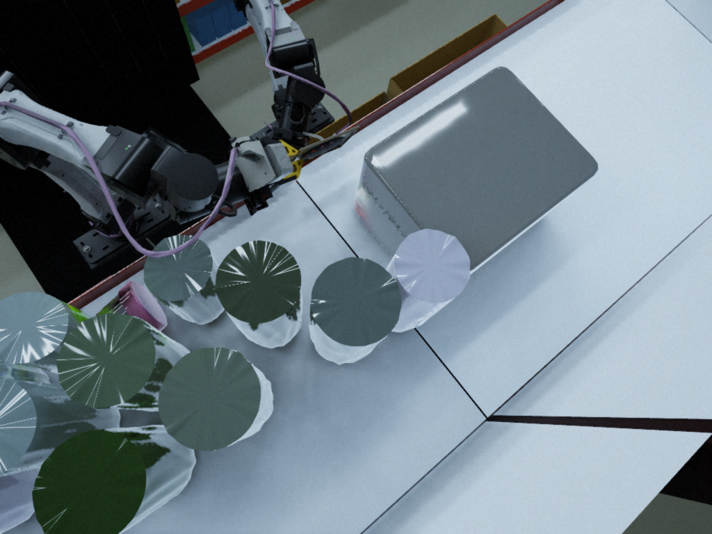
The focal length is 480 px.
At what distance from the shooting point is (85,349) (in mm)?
477

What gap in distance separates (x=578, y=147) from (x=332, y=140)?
0.354m

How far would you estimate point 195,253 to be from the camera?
589 millimetres

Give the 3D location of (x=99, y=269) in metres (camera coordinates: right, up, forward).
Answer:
(-1.126, -0.011, 2.091)

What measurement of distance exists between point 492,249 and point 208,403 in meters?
0.390

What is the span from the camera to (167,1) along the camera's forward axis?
1.898 meters

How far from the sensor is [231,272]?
51.8 cm

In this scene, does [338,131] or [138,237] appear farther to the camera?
[138,237]

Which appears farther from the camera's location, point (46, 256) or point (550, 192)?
point (46, 256)

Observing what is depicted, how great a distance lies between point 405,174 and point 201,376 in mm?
360

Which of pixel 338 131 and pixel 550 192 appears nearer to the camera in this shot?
pixel 550 192

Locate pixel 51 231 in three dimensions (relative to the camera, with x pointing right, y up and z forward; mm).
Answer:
(-1352, 159, 2120)

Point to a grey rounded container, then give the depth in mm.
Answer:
(502, 190), 648 mm

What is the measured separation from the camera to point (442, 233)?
1.825ft

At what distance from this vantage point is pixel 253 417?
0.477 metres

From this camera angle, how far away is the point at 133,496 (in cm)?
44.6

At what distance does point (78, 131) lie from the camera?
24.12 inches

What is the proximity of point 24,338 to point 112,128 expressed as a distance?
0.900ft

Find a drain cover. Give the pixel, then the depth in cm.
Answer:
(316, 147), 69.8 cm
